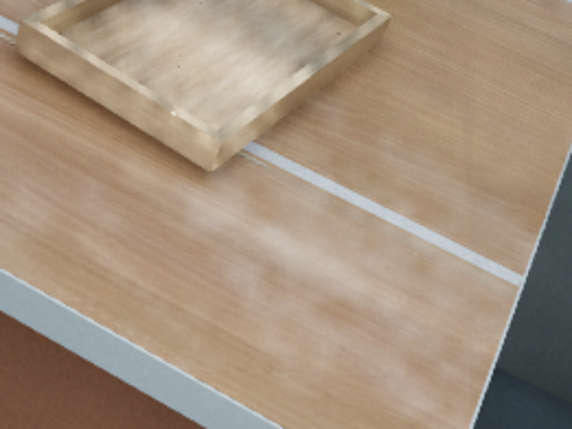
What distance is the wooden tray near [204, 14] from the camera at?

approximately 35.9 in

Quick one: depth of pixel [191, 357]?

approximately 25.5 in

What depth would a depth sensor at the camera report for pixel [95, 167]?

approximately 29.3 in

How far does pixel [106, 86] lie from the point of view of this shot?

approximately 30.8 in

